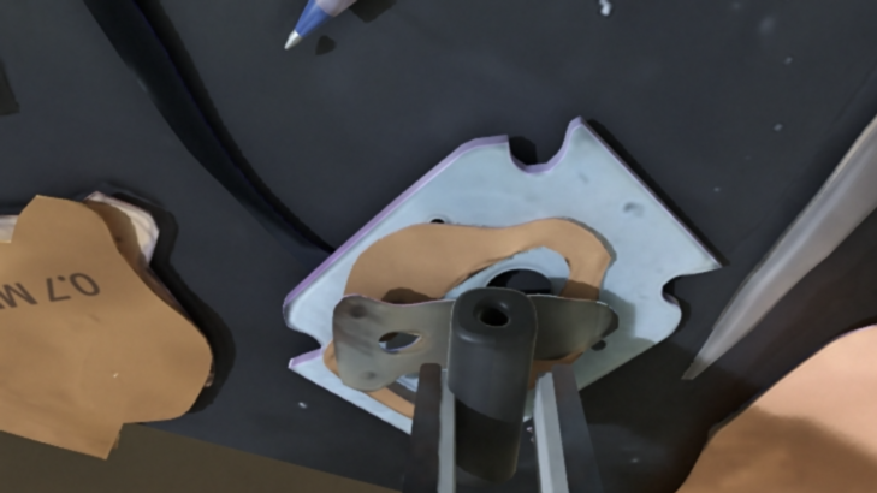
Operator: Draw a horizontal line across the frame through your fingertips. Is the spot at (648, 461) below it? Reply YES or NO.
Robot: YES.
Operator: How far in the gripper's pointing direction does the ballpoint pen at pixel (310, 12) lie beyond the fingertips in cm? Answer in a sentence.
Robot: Moving straight along its axis, the tool tip reaches the level of the ballpoint pen at pixel (310, 12) after 2.3 cm.
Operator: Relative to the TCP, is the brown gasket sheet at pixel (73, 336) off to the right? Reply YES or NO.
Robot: NO
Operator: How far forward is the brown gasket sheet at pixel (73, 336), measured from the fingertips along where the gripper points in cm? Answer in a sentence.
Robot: Along the tool axis, the brown gasket sheet at pixel (73, 336) sits beyond the tool tip by 2.4 cm.
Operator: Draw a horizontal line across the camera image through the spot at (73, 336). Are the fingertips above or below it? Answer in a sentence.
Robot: In the camera image, the fingertips are below the spot at (73, 336).
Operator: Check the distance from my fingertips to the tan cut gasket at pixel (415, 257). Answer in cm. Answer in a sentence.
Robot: From the end effector fingertips to the tan cut gasket at pixel (415, 257) it is 3.5 cm.
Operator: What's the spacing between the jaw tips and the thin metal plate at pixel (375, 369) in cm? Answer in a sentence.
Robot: The gap from the gripper tips to the thin metal plate at pixel (375, 369) is around 3.1 cm.
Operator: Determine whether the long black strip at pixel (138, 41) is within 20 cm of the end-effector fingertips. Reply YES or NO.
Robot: YES
